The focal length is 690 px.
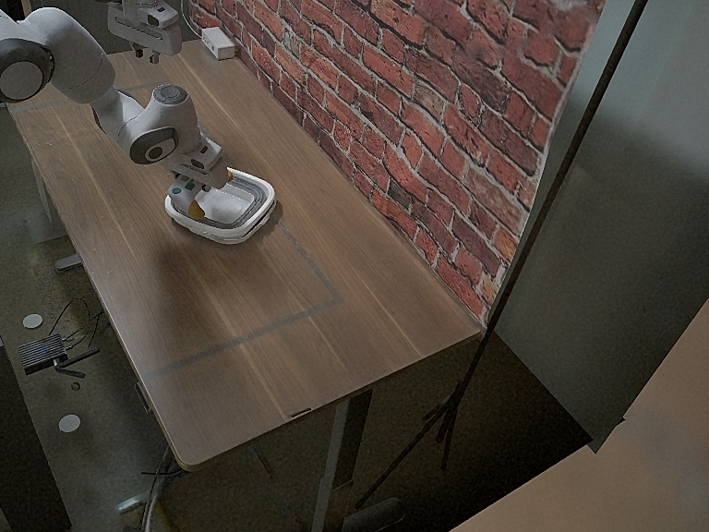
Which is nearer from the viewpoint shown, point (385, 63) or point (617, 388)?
point (385, 63)

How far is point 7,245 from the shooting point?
110.17 inches

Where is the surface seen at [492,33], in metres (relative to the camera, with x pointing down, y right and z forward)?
(-0.447, 0.266, 1.339)

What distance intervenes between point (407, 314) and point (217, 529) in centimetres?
98.5

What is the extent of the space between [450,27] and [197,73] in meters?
1.091

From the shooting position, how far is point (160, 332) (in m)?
1.511

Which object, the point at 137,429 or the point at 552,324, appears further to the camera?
the point at 552,324

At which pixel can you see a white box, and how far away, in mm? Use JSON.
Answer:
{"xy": [218, 40], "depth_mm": 2327}

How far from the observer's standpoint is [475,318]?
5.419ft

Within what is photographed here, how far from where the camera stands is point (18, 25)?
1.120 metres

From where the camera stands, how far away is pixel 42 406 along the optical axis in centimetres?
231.3

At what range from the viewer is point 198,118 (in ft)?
6.828

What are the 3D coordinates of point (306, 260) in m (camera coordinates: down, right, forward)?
(-0.013, -0.120, 1.717)

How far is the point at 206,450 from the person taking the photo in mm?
1329

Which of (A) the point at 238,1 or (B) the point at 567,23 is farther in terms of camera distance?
(A) the point at 238,1

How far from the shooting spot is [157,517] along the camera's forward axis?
6.893ft

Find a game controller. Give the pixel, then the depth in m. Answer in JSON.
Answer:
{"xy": [188, 187], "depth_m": 1.655}

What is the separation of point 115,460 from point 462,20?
1688 mm

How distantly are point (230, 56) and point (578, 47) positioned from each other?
1458mm
